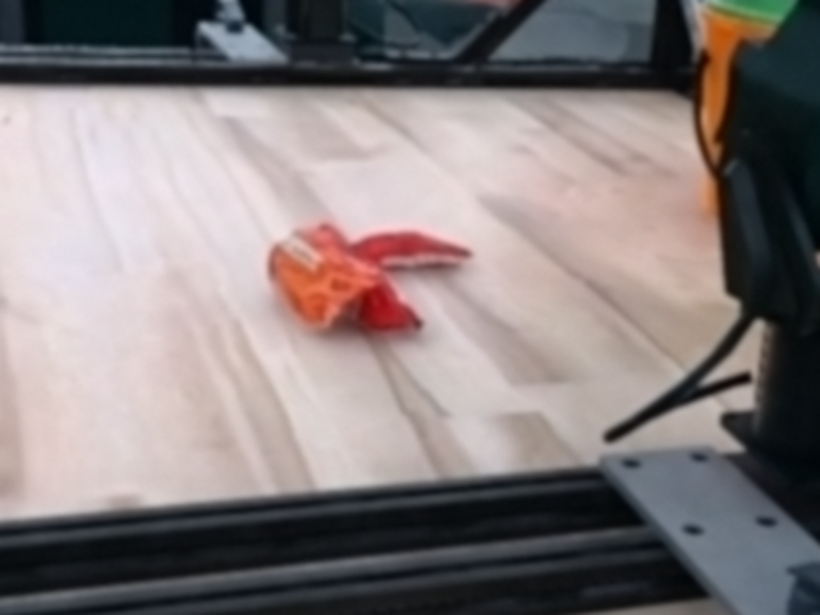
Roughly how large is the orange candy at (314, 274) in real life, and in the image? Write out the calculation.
True size ≈ 4.9 cm
Opposite edges: (285, 303), (349, 241)
Size in pixels = √((349 − 285)² + (303 − 241)²) = 89 px
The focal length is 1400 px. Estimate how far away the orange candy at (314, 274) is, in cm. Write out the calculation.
Distance from the camera = focal length × true size / size in pixels = 1400 × 4.9 / 89 = 77.1 cm
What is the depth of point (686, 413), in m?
0.67
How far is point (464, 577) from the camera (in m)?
0.47
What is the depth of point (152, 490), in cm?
54.8
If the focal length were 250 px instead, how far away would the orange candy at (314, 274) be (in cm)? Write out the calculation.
Distance from the camera = focal length × true size / size in pixels = 250 × 4.9 / 89 = 13.8 cm
